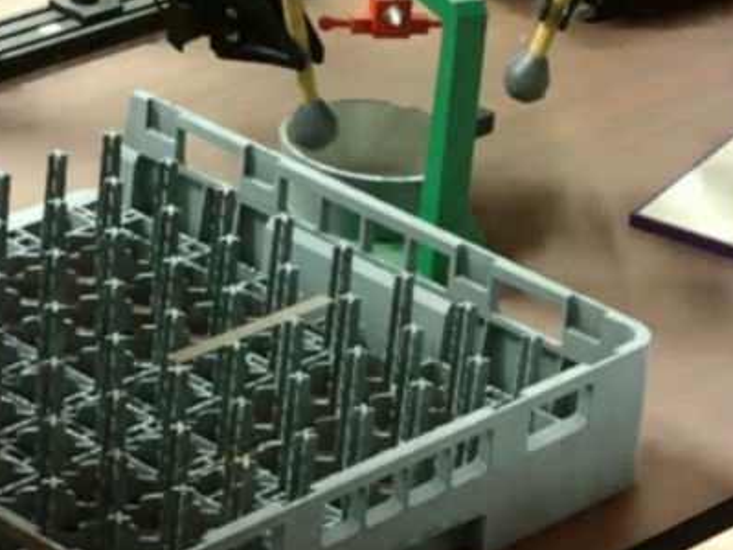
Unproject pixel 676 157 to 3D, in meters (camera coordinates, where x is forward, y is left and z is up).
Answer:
(3.134, -0.233, 0.088)

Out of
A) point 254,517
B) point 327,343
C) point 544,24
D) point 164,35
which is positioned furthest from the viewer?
point 164,35

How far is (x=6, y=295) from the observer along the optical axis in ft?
9.054

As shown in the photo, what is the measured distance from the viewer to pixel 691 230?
9.809ft

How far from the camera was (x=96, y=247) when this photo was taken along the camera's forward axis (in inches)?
111.46

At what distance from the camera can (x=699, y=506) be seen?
264.8 centimetres

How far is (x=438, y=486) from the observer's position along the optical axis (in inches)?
98.58

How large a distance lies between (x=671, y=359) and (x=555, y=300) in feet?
0.594

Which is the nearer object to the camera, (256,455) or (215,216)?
(256,455)

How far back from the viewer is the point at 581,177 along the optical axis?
308.4 centimetres

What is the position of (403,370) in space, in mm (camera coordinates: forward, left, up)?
(2632, -23, -60)

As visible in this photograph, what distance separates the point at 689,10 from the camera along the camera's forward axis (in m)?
3.402

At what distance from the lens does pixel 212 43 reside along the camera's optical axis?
9.670 feet

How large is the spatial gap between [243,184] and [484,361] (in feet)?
1.030

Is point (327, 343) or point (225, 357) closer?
point (225, 357)

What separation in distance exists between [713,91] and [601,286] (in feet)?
1.252

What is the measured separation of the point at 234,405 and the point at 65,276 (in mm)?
322

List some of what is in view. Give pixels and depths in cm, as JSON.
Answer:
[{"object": "gray dishwasher rack", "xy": [112, 418], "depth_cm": 250.6}, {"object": "red mechanism", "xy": [381, 26], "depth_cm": 290.1}, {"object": "pestle", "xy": [313, 120], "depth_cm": 292.5}]
